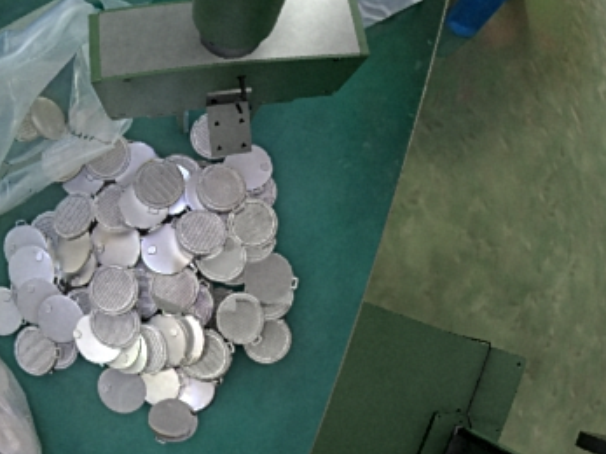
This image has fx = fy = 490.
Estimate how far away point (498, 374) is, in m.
1.007
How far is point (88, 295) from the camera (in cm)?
36.7
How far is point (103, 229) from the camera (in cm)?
36.8
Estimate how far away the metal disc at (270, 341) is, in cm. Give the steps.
Actual size ≈ 4.1 cm
Edges: (254, 359), (287, 325)
Size in pixels = √((287 - 254)² + (359 - 325)²) = 47 px
Depth = focal length · actual size / size in pixels = 490 · 4.1 / 47 = 42.7 cm
